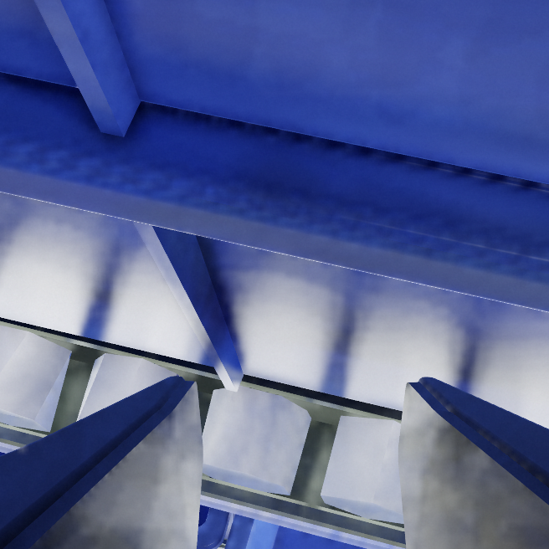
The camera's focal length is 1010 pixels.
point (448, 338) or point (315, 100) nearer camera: point (315, 100)
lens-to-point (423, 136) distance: 12.5 centimeters
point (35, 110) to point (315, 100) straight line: 4.0 centimeters
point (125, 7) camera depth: 11.4 centimeters
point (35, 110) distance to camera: 13.7 centimeters
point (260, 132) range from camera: 13.4 centimeters
